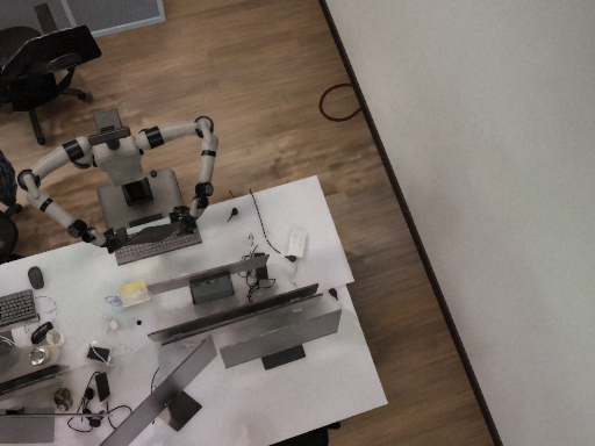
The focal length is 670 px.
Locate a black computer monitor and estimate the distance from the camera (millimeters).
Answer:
(202, 289), 3148 millimeters

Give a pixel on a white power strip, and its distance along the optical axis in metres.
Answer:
[298, 245], 3.421 metres

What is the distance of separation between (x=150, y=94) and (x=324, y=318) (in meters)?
2.245

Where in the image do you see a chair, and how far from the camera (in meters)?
(48, 65), 3.247 meters

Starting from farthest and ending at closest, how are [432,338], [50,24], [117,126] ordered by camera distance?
[432,338], [50,24], [117,126]

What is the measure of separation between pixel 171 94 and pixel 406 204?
1.709 meters

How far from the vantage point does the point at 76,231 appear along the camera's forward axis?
2.825 meters

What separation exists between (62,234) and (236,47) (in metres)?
1.706

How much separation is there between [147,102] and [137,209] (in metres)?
0.822

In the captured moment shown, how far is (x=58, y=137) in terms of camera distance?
430.6 centimetres

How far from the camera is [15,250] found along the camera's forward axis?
407.8 cm

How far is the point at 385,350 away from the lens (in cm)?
411.1

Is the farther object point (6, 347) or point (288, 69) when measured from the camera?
point (288, 69)

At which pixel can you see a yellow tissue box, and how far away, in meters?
(137,289), 3.246 meters

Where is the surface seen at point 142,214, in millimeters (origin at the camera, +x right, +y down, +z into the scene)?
(-928, -52, 4017)

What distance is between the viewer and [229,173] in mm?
4342

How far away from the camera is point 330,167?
441.8 centimetres

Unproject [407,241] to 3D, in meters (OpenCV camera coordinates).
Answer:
(0.707, 0.116, 4.323)

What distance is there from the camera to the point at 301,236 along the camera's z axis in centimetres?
343.6

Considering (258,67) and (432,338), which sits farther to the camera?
(258,67)

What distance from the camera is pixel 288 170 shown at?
14.391ft
